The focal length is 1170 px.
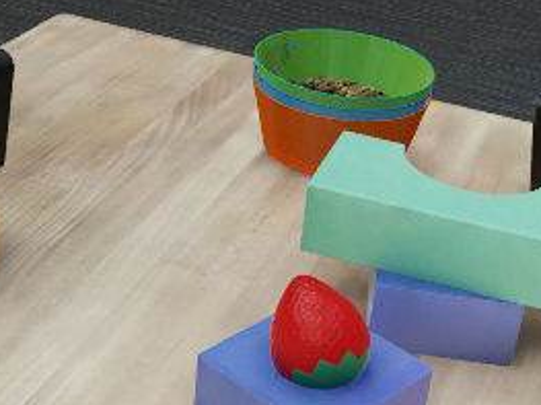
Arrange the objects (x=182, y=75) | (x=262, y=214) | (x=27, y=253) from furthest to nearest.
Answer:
(x=182, y=75)
(x=262, y=214)
(x=27, y=253)

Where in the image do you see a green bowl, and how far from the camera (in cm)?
[387, 66], 80.8 cm

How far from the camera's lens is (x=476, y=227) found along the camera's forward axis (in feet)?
1.839

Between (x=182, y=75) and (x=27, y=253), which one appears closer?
(x=27, y=253)

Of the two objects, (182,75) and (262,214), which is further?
(182,75)

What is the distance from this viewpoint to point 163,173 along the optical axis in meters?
0.738

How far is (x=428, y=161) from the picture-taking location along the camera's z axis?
793 millimetres

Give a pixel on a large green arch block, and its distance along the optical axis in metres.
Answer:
(363, 218), 0.577 metres

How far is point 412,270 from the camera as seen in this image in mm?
581

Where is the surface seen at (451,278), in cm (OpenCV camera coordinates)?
(9.0, 3.8, 57.6)

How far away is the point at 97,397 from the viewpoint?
539mm

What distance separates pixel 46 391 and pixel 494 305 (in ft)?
0.716

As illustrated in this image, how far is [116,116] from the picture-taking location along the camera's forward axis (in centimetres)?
80.6

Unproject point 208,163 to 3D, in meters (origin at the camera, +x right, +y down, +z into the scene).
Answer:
(-0.040, -0.025, 0.757)

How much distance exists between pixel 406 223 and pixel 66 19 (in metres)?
0.480

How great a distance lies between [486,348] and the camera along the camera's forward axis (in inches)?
23.05

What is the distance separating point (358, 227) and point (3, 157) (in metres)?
0.174

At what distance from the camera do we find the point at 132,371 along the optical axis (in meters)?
0.558

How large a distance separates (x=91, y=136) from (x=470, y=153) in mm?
260
